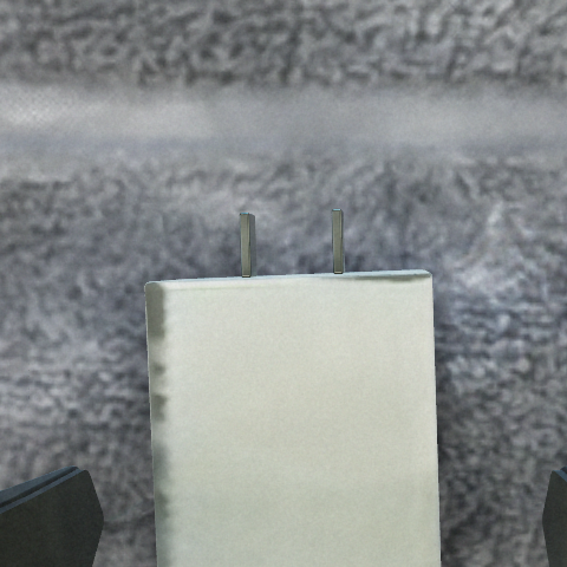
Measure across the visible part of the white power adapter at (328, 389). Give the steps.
Physical size ≈ 3.7 cm
Edge pixels: (150, 395), (435, 386)
Size in the image = sqrt((435 - 150)^2 + (395 - 386)^2) = 285 px
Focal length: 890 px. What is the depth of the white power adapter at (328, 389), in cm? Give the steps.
Distance from the camera = focal length * physical size / size in the image = 890 * 3.7 / 285 = 11.6 cm
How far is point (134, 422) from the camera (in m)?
0.138
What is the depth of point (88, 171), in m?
0.141
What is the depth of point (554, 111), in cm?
14.2
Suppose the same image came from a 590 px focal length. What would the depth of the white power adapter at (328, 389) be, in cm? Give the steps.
Distance from the camera = focal length * physical size / size in the image = 590 * 3.7 / 285 = 7.7 cm
